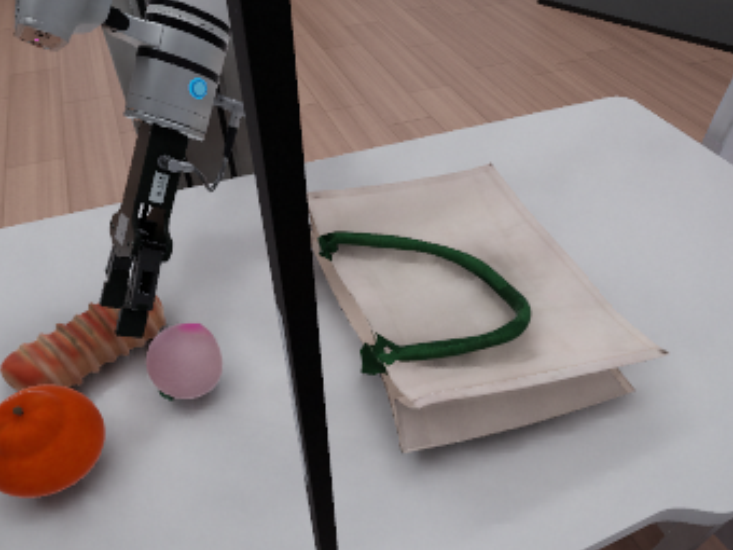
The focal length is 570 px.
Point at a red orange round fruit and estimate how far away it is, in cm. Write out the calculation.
Pixel: (20, 462)
Edges: (1, 403), (78, 480)
Size in the image = sqrt((78 - 1)^2 + (480 - 403)^2) = 109 px
Real size: about 8.0 cm
Depth = focal length * real size / size in the image = 570 * 8.0 / 109 = 41.8 cm
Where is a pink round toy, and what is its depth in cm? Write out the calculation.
Pixel: (177, 376)
Edges: (146, 362), (222, 362)
Size in the image = 222 - 146 = 76 px
Real size: about 6.1 cm
Depth = focal length * real size / size in the image = 570 * 6.1 / 76 = 45.8 cm
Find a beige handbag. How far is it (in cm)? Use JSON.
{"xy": [445, 318], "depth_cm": 50.9}
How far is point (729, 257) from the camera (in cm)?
65.9
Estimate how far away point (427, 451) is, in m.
0.48
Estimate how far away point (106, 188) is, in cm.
196.7
